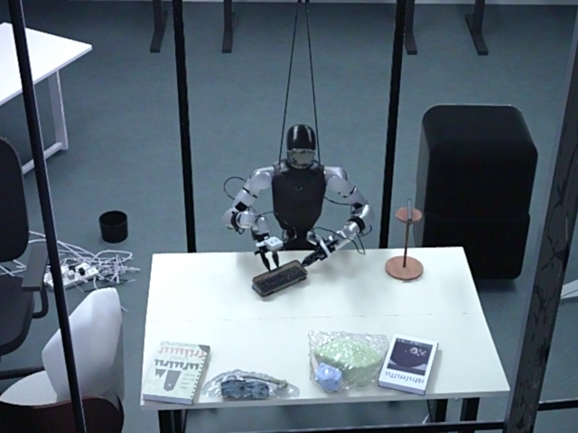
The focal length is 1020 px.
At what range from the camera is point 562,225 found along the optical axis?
108.49 inches

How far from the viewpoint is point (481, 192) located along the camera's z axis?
4638 mm

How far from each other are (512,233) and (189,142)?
1.56 meters

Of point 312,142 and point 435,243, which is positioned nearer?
point 312,142

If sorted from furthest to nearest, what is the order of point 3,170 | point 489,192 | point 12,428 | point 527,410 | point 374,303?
point 489,192 → point 3,170 → point 374,303 → point 12,428 → point 527,410

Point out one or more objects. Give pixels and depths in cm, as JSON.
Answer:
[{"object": "clear plastic bag", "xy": [274, 387], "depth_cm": 324.3}, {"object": "brown wooden stand", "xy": [410, 271], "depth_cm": 380.1}, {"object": "screwdriver bit case", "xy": [262, 288], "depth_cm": 367.4}, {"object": "book", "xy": [414, 373], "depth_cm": 332.8}]

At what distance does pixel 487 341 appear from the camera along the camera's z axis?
11.487ft

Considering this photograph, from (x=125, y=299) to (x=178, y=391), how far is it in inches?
67.29

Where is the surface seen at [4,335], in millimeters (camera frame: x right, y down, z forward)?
(-1101, 459, 3968)

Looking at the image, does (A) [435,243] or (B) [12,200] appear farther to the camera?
(A) [435,243]

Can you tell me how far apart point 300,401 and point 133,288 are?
1892 mm

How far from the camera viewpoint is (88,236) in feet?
17.48

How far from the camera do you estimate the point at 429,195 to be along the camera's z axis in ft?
15.41

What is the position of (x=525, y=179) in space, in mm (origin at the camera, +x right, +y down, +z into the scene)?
(1070, -170, 4602)

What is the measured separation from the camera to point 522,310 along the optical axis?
15.919ft

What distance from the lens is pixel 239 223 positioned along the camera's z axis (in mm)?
3739

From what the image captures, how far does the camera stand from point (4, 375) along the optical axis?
14.123 ft

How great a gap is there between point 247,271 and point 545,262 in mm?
1318
